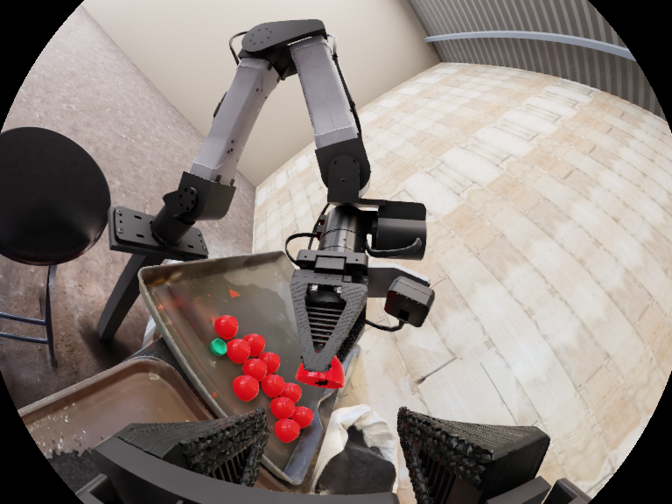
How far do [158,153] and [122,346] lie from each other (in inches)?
46.16

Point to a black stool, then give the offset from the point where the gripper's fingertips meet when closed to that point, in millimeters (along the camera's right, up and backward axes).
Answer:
(66, 203), offset (-415, 161, -104)

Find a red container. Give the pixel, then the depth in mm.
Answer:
(337,379), 172 mm

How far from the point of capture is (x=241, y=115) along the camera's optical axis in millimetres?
291

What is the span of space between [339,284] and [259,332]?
1.031ft

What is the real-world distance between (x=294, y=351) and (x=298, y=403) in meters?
0.127

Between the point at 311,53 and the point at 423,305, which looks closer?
the point at 423,305

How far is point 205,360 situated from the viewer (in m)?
0.296

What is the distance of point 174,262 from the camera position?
0.750m

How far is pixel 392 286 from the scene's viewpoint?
0.213m

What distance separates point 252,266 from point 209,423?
539mm

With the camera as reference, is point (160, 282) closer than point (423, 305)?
No

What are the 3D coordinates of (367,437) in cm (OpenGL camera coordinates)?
(7.8, -45.6, -47.9)

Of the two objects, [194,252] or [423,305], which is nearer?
[423,305]

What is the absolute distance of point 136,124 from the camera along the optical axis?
3.307 ft

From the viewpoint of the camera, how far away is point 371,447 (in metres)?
0.473

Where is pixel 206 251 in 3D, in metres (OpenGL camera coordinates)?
(-0.254, 0.001, -0.433)

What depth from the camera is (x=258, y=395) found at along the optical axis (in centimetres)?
33.3

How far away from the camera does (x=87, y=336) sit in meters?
0.375
